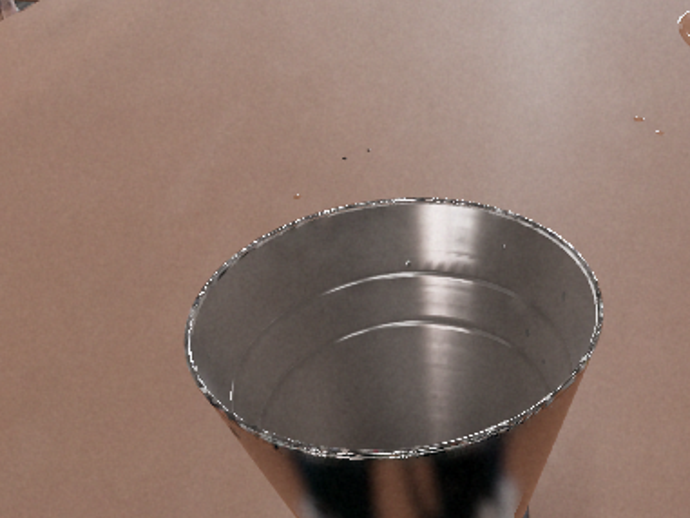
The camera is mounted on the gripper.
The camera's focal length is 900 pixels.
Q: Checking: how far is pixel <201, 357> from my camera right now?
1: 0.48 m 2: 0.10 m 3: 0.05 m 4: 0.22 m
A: 2
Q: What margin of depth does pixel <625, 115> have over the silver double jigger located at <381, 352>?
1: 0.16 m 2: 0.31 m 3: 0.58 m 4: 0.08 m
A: 2
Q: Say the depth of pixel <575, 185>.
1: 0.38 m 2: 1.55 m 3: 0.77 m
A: 1
